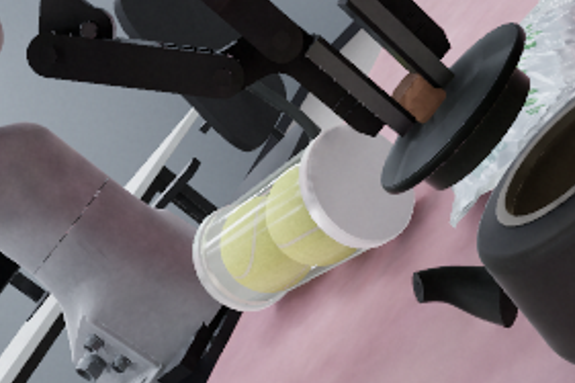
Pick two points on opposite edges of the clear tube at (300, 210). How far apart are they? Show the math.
Real span ≈ 6.8 cm
Edges: (279, 168), (329, 268)
Apparent span = √((329 - 279)² + (268 - 168)²) = 112 px
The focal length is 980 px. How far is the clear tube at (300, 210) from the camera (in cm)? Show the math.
Distance from the camera = focal length × real span / apparent span = 980 × 6.8 / 112 = 59.5 cm
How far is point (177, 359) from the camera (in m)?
0.82
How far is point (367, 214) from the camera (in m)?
0.56
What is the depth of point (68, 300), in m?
0.85
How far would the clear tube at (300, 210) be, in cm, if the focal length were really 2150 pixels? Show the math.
Distance from the camera = focal length × real span / apparent span = 2150 × 6.8 / 112 = 130.5 cm
